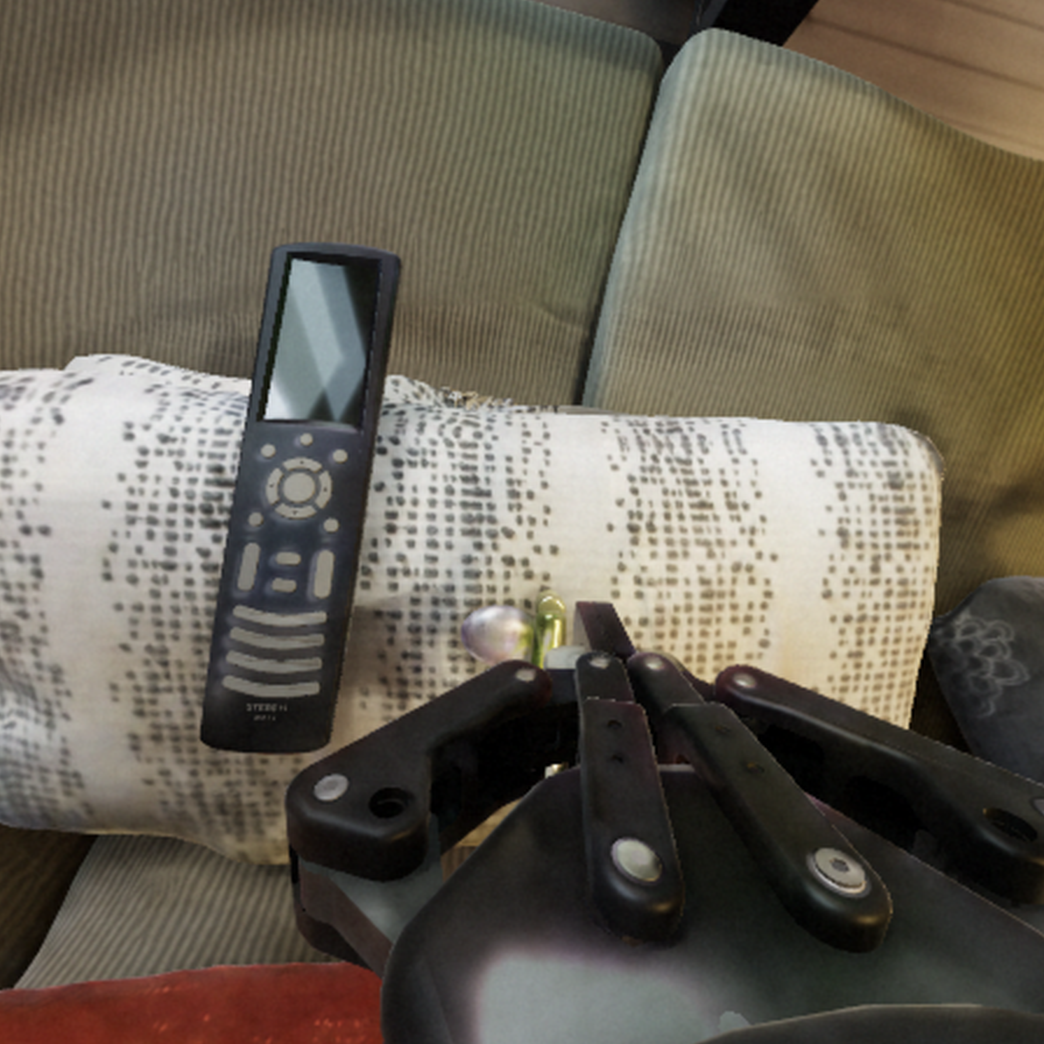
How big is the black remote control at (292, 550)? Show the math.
Actual span ≈ 23.1 cm
Edge pixels: (263, 754), (337, 242)
Span in the image = √((337 - 263)² + (754 - 242)²) = 517 px
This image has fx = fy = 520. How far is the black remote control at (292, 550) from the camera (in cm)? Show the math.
Depth = focal length · actual span / span in the image = 520 · 23.1 / 517 = 23.2 cm
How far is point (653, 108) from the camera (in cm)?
39.6
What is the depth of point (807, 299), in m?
0.389
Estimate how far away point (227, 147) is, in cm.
36.8
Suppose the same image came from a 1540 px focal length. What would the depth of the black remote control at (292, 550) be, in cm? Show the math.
Depth = focal length · actual span / span in the image = 1540 · 23.1 / 517 = 68.8 cm
